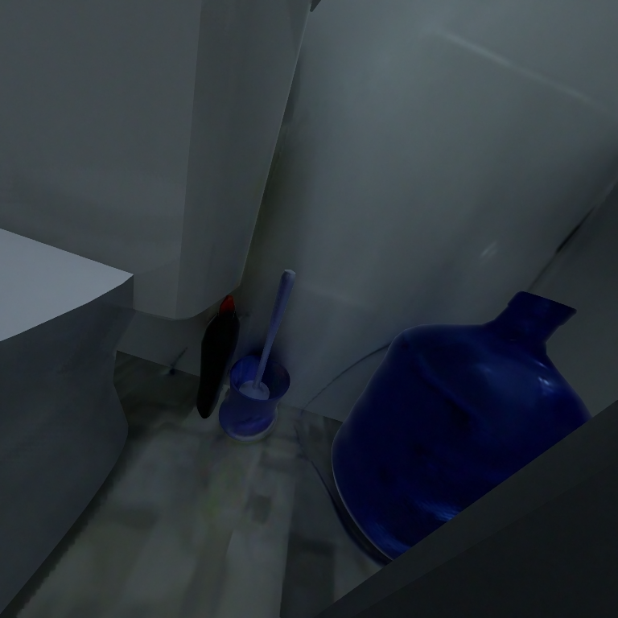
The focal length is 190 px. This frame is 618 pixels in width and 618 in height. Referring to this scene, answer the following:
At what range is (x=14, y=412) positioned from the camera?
0.12 m

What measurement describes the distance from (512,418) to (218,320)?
17.60 inches

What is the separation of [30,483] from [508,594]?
0.39 m

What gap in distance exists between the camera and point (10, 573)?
20.4cm

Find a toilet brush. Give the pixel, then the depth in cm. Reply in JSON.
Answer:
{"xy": [282, 298], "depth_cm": 34.5}

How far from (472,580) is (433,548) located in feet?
0.14

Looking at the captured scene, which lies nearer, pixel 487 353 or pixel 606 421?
pixel 606 421

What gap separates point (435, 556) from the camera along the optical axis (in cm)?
11.4

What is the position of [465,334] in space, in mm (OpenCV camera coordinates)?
(229, 37, 283)

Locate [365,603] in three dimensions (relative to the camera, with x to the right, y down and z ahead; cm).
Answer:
(4.3, 22.0, 14.5)

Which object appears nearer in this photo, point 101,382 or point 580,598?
point 580,598

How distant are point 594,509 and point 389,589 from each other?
14.2 centimetres

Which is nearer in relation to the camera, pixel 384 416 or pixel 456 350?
pixel 456 350

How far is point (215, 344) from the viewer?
0.38 m

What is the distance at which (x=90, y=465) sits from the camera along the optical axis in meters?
0.27

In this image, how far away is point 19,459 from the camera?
16.2 cm

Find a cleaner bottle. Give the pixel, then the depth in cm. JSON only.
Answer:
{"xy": [225, 333], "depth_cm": 38.3}

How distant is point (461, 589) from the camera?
0.10 meters

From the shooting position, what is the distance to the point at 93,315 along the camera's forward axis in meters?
0.15
